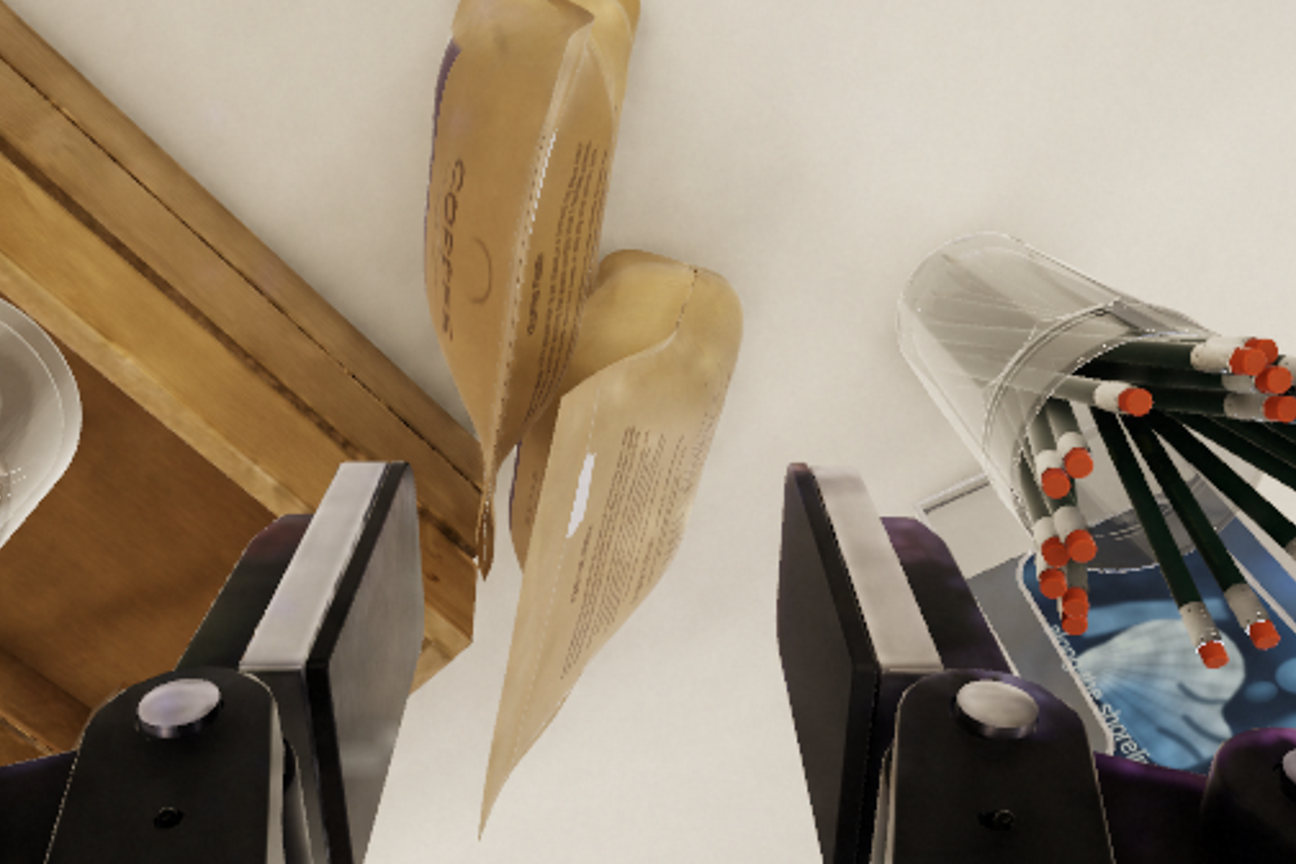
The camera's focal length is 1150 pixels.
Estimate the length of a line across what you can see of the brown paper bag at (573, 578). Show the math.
Actual size ≈ 17.7 cm
Endpoints: (516, 766), (671, 260)
Size in the image = √((671 − 516)² + (766 − 260)²) = 529 px
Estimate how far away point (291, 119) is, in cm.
41.1
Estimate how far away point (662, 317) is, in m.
0.366
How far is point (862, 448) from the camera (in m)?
0.483
